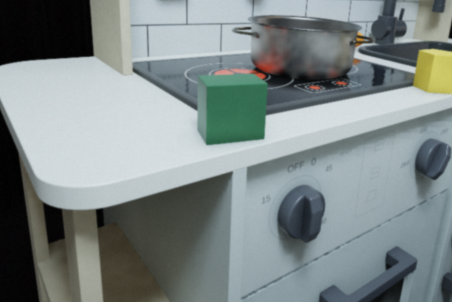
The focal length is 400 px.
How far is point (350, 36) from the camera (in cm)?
39.7
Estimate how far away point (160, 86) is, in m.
0.349
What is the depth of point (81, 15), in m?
1.067
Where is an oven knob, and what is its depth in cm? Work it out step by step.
Pixel: (426, 165)
Edge pixels: (424, 175), (440, 141)
Apparent span = √((440 - 424)² + (175 - 141)²) = 38 px
Physical span ≈ 3.8 cm
Distance = focal length × physical span / apparent span = 400 × 3.8 / 38 = 40.0 cm
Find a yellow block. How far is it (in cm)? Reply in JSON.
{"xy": [427, 78], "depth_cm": 40.2}
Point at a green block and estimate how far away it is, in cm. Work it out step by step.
Pixel: (222, 118)
Edge pixels: (197, 109), (265, 109)
Apparent span = 265 - 197 = 68 px
Physical span ≈ 4.3 cm
Distance = focal length × physical span / apparent span = 400 × 4.3 / 68 = 25.3 cm
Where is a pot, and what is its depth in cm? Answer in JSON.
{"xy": [299, 56], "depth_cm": 38.3}
